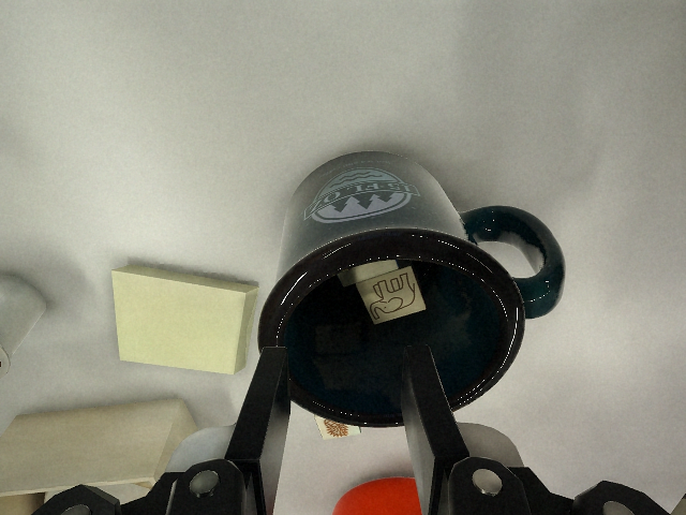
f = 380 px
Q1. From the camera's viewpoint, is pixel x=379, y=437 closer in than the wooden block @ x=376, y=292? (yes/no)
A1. no

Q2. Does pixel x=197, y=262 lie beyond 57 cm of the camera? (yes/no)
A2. no

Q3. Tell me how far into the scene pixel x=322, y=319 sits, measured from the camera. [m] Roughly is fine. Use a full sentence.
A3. In camera coordinates, pixel x=322, y=319 has a depth of 0.21 m.

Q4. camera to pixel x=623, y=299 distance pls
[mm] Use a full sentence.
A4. Pixel x=623, y=299 lies at roughly 265 mm from the camera.

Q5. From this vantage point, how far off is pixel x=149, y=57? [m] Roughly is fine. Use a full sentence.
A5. Relative to the camera, pixel x=149, y=57 sits at a depth of 0.17 m.

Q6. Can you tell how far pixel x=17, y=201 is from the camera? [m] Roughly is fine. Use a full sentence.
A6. The distance between the lens and pixel x=17, y=201 is 0.21 m.

